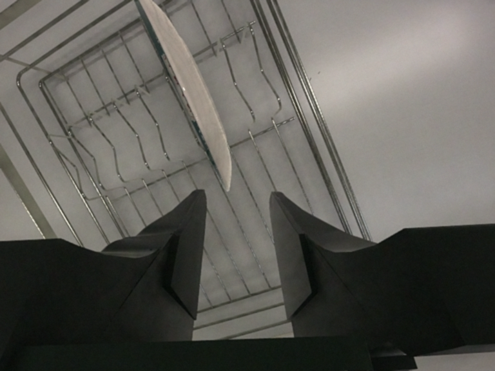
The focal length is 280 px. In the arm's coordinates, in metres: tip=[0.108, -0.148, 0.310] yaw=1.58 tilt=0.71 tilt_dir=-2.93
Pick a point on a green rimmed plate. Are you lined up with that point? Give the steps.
Green rimmed plate: at (176, 67)
Where the gripper would land if lowered vertically: (268, 147)
Offset right in the picture ≈ -0.040 m
Offset up in the picture ≈ 0.067 m
Picture right, in the arm's axes = (cos(yaw), sin(yaw)) = (cos(1.58), sin(1.58)) = (-0.009, 1.000)
Picture up, in the arm's axes = (-sin(yaw), cos(yaw)) = (-1.000, -0.009)
Move = offset right × picture right + offset up × picture up = -0.040 × (-0.009, 1.000) + 0.067 × (-1.000, -0.009) = (-0.067, -0.041) m
Target = tip + move = (0.108, -0.148) + (-0.067, -0.041) = (0.041, -0.189) m
Length of the move = √((-0.067)² + (-0.041)²) = 0.079 m
Lined up (within 0.02 m)? 0.079 ≥ 0.02, so no
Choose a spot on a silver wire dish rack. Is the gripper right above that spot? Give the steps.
Silver wire dish rack: at (72, 61)
Where the gripper would land if lowered vertically: (268, 147)
Offset right in the picture ≈ -0.230 m
Offset up in the picture ≈ 0.105 m
Picture right, in the arm's axes = (cos(yaw), sin(yaw)) = (cos(1.58), sin(1.58)) = (-0.009, 1.000)
Picture up, in the arm's axes = (-sin(yaw), cos(yaw)) = (-1.000, -0.009)
Move = offset right × picture right + offset up × picture up = -0.230 × (-0.009, 1.000) + 0.105 × (-1.000, -0.009) = (-0.103, -0.231) m
Target = tip + move = (0.108, -0.148) + (-0.103, -0.231) = (0.005, -0.379) m
Length of the move = √((-0.103)² + (-0.231)²) = 0.253 m
Lined up (within 0.02 m)? 0.253 ≥ 0.02, so no
